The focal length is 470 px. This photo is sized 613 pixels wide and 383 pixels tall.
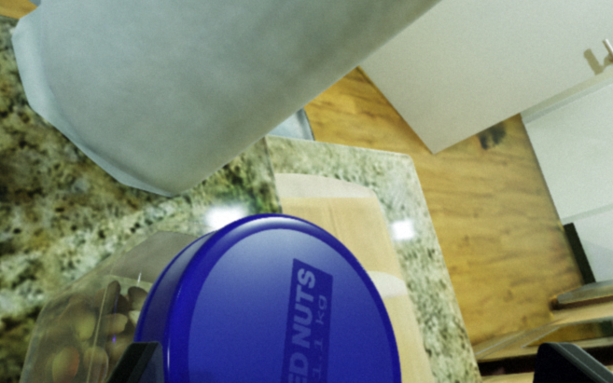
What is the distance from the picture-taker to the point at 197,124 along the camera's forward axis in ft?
0.92

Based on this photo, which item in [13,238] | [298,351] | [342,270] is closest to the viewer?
[298,351]

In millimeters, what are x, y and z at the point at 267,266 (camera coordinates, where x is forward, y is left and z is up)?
(169, 15, -28)

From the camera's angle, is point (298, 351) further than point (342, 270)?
No

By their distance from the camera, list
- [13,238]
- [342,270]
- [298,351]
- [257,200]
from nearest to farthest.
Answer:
[298,351], [342,270], [13,238], [257,200]

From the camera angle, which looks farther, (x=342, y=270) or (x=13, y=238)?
(x=13, y=238)

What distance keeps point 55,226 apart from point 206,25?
0.540ft

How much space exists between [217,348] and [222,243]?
36 mm

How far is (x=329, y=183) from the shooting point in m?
0.64

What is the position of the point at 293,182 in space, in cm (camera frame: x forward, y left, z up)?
(59.3, 1.9, 1.0)

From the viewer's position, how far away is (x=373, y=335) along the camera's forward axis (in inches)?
7.68

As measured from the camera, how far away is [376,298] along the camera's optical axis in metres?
0.20

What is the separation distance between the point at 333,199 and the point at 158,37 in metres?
0.42

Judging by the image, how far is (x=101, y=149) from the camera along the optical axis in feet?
1.04

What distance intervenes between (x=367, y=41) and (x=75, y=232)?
0.21m

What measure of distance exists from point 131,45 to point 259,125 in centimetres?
8.4

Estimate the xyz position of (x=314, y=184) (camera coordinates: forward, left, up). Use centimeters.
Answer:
(62.0, -0.9, 0.6)

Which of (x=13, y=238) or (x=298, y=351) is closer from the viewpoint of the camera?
(x=298, y=351)

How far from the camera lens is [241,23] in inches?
8.68

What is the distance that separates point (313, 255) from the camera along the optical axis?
0.19 metres

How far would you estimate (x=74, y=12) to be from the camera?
0.26 metres

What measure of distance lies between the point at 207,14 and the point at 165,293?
0.14 meters

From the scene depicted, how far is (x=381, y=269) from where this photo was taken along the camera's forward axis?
651mm
